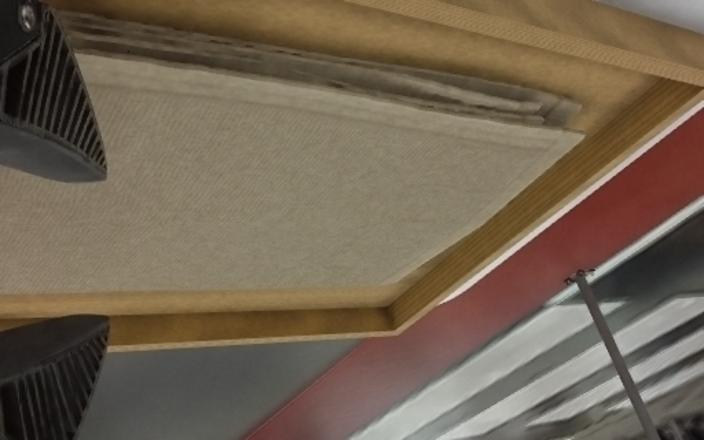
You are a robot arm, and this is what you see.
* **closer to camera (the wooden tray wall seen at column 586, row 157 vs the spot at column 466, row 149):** The spot at column 466, row 149.
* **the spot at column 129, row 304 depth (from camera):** 0.410 metres.
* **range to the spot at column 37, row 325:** 0.183 metres.
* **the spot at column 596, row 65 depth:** 0.338 metres.
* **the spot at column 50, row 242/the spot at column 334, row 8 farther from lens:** The spot at column 50, row 242.
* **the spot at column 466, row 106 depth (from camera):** 0.313 metres.
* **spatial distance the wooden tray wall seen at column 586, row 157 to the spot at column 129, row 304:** 0.241 metres.
